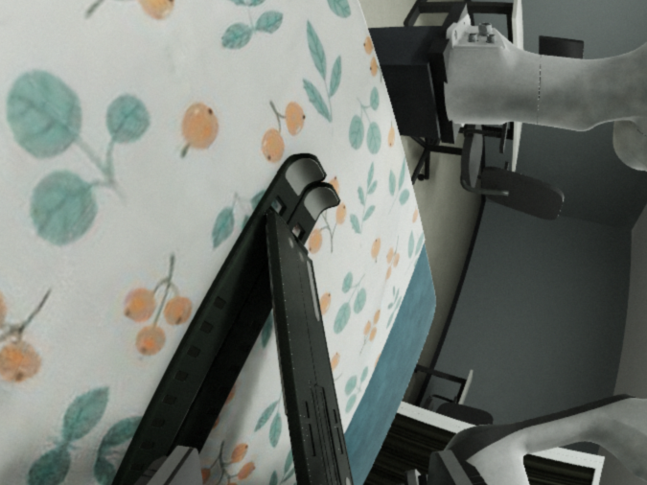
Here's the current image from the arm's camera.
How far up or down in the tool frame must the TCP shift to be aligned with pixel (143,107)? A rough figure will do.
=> 15 cm up
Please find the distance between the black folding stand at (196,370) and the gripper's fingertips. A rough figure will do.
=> 11 cm
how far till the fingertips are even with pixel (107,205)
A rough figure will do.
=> 2 cm
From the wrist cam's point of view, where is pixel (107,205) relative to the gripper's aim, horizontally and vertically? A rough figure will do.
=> 9 cm left, 10 cm up
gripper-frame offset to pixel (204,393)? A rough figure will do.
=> 7 cm left, 1 cm down, 9 cm forward
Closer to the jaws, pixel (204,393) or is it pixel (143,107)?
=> pixel (204,393)
